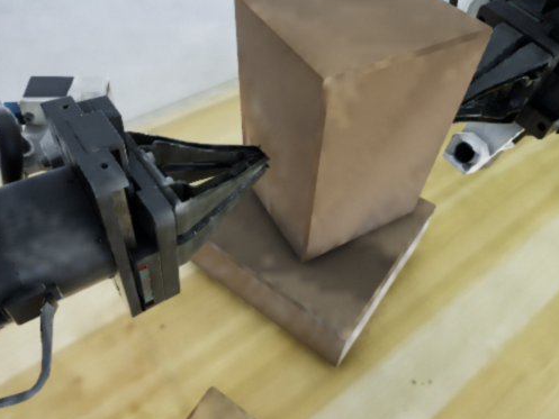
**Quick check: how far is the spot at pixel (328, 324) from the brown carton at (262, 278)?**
About 5.8 cm

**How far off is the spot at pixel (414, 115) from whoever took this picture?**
About 24.0 cm

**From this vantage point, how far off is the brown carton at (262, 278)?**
About 30.3 cm

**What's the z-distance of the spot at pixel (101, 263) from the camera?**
About 17.9 cm

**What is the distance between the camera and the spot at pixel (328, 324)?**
About 28.1 cm

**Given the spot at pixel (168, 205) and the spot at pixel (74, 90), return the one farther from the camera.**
The spot at pixel (74, 90)

